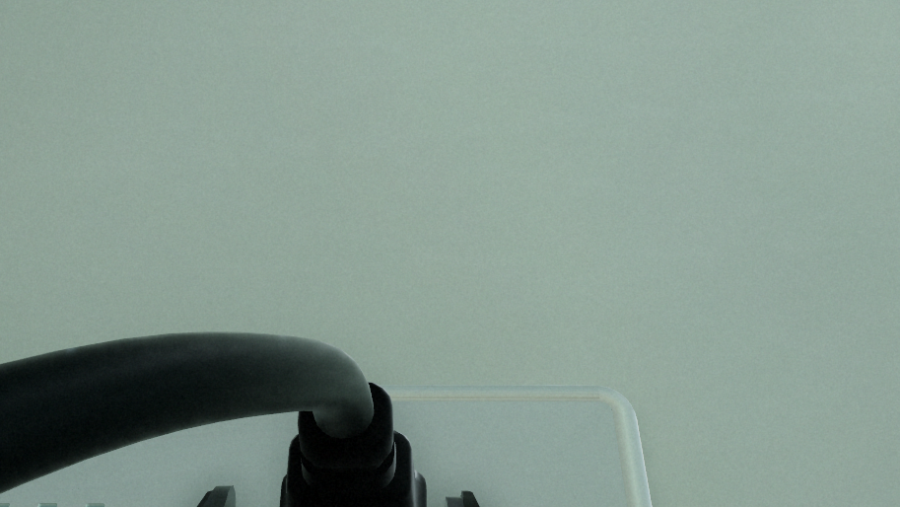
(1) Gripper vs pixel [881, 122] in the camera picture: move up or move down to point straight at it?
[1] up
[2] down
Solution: [1] up
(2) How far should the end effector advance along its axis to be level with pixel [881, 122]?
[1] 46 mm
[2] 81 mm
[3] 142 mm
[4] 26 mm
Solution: [2] 81 mm
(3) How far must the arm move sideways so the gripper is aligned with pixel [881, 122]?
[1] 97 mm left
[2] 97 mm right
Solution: [2] 97 mm right
